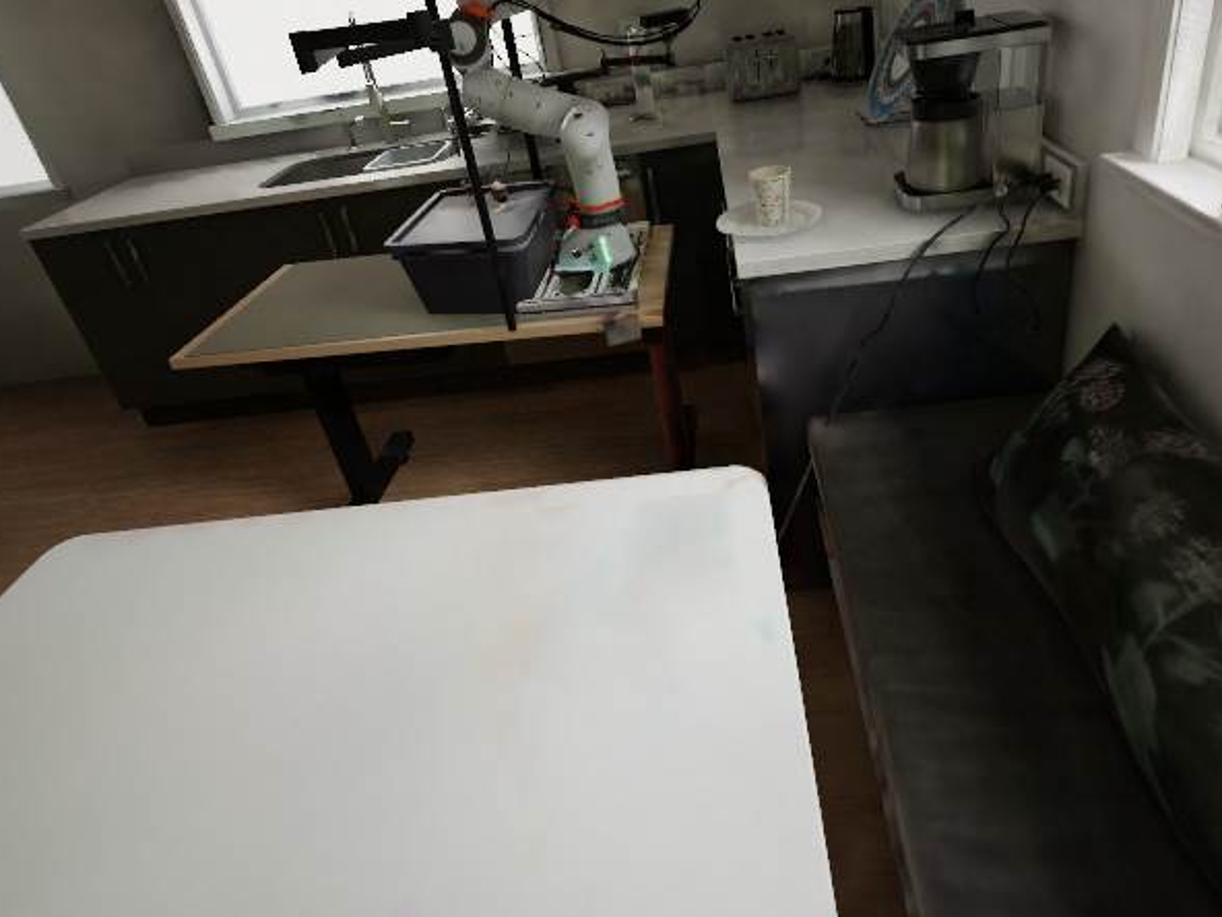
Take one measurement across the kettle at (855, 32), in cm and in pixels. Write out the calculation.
Actual span ≈ 24.7 cm
Endpoints: (855, 4), (855, 80)
Span in pixels = 80 - 4 = 76 px
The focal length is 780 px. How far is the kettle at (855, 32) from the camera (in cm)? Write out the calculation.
Distance from the camera = focal length × actual span / span in pixels = 780 × 24.7 / 76 = 253.5 cm
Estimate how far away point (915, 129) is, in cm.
159.3
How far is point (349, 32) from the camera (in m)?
1.069
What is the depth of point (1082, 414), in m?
1.217
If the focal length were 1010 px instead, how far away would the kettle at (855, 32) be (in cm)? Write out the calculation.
Distance from the camera = focal length × actual span / span in pixels = 1010 × 24.7 / 76 = 328.2 cm
